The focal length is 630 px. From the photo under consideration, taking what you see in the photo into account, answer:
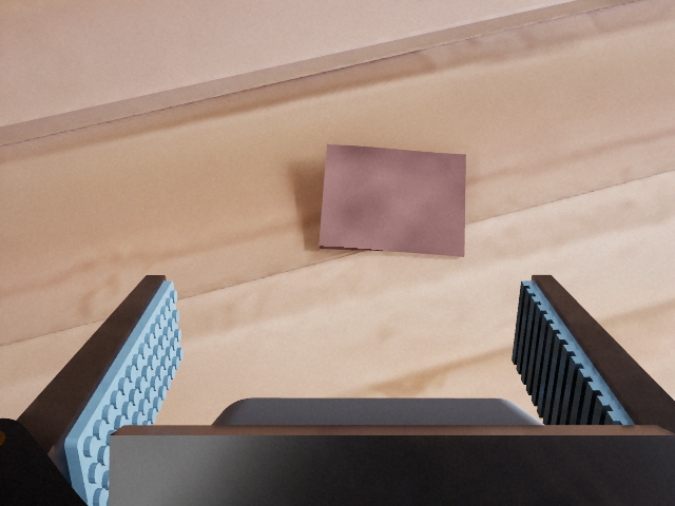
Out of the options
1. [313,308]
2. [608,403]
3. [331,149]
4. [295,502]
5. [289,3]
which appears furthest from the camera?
[289,3]

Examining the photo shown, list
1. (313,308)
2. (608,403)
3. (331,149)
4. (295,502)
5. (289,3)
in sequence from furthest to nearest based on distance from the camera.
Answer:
(289,3) → (331,149) → (313,308) → (608,403) → (295,502)

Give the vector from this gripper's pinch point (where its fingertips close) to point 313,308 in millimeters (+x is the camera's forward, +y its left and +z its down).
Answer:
(102, 13, 12)

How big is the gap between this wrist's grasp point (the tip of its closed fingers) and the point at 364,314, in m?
0.10

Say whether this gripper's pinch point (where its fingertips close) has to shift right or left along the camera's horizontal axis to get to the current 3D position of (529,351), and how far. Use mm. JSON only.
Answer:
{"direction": "right", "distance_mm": 41}

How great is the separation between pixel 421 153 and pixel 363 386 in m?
0.11

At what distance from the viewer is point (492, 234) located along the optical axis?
0.922ft

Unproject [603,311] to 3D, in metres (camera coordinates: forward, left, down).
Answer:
(0.264, -0.112, 0.025)

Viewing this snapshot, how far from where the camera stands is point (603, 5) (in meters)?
0.36

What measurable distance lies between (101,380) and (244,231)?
177mm

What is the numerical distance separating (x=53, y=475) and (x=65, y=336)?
0.657 ft

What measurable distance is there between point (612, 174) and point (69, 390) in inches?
10.40

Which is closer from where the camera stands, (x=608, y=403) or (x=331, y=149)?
(x=608, y=403)

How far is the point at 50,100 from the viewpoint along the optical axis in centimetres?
31.9

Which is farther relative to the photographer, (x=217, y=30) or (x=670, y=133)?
(x=217, y=30)

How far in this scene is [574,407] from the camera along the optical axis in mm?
116

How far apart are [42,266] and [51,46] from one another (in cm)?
13.2

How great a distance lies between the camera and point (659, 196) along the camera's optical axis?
0.29m

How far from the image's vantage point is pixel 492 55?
1.077 ft

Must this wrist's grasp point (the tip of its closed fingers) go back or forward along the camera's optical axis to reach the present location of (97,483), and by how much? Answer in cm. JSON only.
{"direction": "back", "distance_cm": 6.2}

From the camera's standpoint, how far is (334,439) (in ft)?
0.10

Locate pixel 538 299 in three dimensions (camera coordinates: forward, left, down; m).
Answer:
(0.139, -0.045, 0.010)

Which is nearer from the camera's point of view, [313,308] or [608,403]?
[608,403]

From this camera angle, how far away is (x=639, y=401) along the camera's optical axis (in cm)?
10.2

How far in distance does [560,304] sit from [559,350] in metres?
0.01

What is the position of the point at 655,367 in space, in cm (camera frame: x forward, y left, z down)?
(25.3, -12.8, 4.6)

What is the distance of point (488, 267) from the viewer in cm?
27.4
